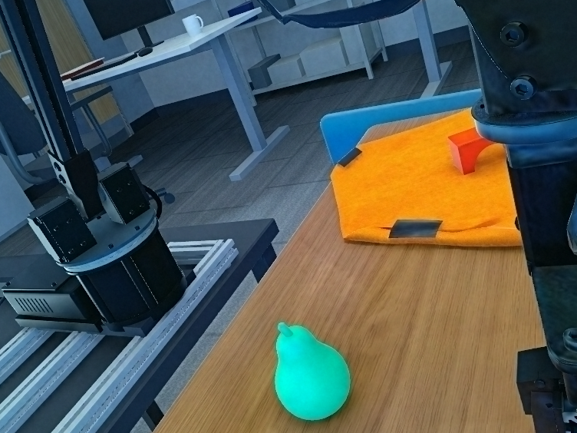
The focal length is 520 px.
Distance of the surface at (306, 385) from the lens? about 10.6 inches
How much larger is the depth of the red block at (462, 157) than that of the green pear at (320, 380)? about 7.4 inches
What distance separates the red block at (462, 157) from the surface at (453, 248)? about 4.4 inches
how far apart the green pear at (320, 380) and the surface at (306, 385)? about 0.3 inches
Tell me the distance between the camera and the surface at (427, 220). about 16.1 inches
